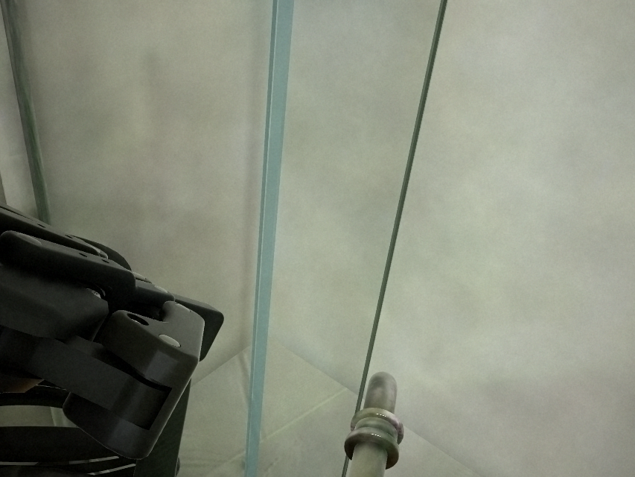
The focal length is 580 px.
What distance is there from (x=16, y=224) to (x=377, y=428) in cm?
22.8

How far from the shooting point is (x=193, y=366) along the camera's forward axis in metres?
0.14

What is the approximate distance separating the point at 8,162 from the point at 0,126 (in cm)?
6.8

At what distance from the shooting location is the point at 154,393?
132 millimetres

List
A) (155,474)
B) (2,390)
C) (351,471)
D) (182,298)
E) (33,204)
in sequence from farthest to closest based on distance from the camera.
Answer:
(33,204), (155,474), (351,471), (182,298), (2,390)

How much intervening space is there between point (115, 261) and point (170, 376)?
782 millimetres

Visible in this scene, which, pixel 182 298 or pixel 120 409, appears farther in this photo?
pixel 182 298

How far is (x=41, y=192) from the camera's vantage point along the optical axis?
3.570 feet

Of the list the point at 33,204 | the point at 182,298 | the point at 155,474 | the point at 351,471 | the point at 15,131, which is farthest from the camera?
the point at 33,204

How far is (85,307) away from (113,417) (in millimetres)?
29

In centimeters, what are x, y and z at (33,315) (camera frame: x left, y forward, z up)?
(6.0, 12.2, -1.6)

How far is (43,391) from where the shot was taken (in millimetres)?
992

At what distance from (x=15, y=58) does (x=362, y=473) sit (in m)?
0.93

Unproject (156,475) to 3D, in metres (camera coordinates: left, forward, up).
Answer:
(0.211, 0.761, -0.310)

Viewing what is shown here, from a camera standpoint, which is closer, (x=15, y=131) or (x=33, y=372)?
(x=33, y=372)

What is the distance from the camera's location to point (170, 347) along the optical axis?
0.434 ft

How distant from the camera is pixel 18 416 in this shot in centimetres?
130.1

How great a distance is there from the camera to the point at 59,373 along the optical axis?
0.13m

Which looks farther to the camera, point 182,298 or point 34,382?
point 182,298

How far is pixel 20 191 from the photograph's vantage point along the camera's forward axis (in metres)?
1.07

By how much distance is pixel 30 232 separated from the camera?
0.540 ft

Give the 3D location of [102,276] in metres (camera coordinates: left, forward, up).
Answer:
(0.061, 0.164, -0.011)
